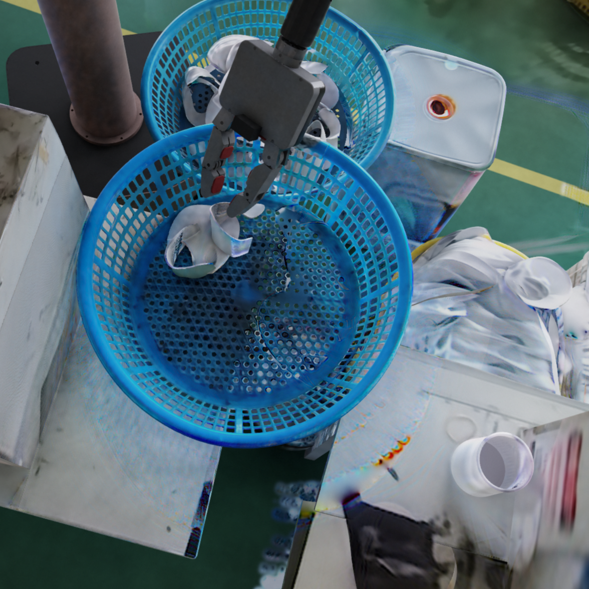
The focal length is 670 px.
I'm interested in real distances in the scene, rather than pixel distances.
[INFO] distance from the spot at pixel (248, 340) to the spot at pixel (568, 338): 0.93 m
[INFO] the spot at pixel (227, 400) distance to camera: 1.12 m
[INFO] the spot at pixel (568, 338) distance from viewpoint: 1.69 m
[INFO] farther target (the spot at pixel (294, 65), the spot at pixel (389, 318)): The spot at pixel (389, 318)
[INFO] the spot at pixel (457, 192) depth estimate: 1.66 m
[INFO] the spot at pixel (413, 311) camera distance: 1.56 m
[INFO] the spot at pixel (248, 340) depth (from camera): 1.16 m
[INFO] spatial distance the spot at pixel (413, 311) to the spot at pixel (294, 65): 0.73 m
